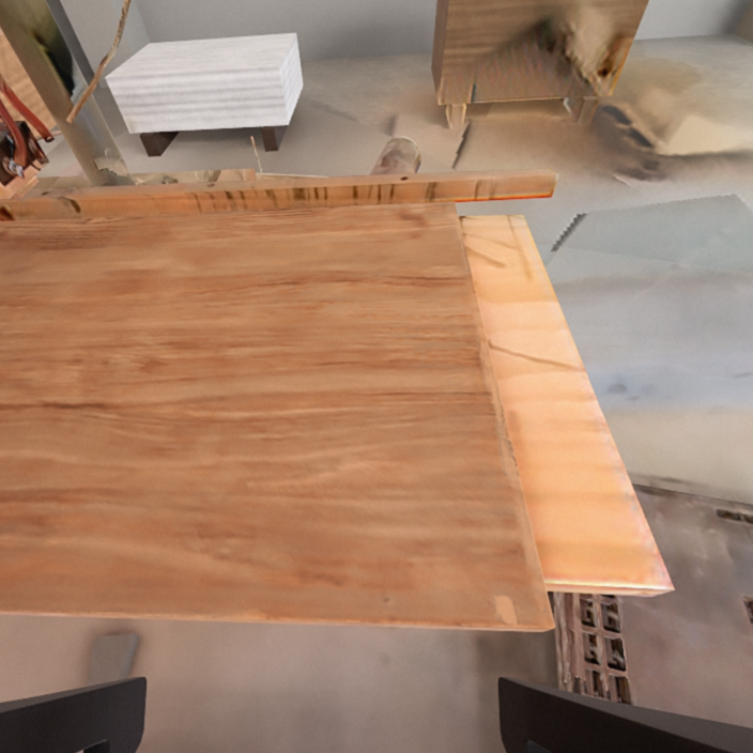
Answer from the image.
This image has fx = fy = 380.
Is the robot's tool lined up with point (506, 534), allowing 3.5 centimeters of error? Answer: No.
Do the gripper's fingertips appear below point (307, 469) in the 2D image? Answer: Yes.
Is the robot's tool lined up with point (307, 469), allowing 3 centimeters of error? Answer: No.
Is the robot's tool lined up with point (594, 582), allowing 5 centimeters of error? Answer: No.
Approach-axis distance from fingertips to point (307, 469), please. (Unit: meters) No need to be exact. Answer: Around 0.10 meters forward.
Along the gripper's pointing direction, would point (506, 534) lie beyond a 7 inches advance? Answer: No.
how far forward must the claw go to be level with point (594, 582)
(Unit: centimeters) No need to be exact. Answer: Roughly 8 centimeters ahead of the tips.
